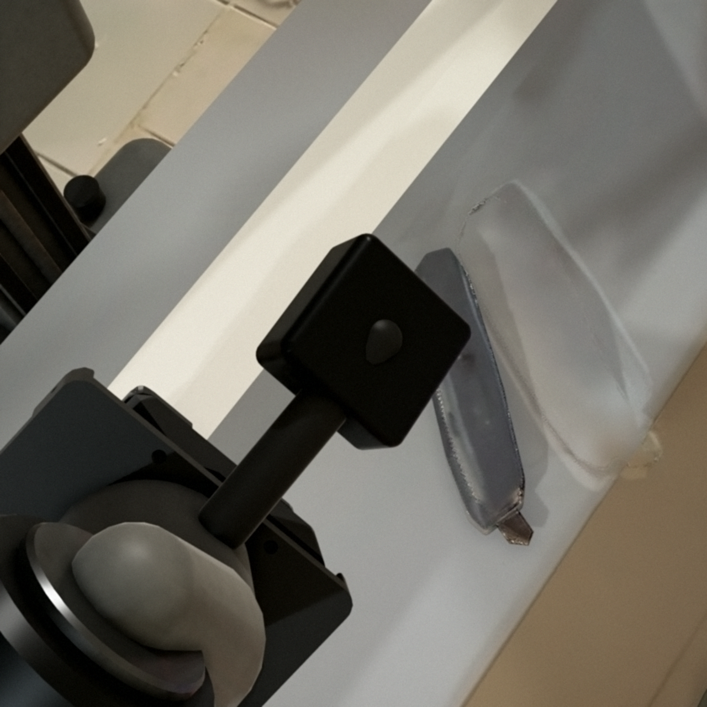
From this vantage point, how far off is the spot at pixel x=90, y=546 in cm?
20.4
Does the spot at pixel x=111, y=669 appear closer to the camera than the spot at pixel x=126, y=172 in this picture?
yes
What's the distance between the spot at pixel x=90, y=546 and the spot at pixel x=423, y=159 in cm?
26.0
Can you tell how far the spot at pixel x=189, y=367 is from the camera in cm?
41.6
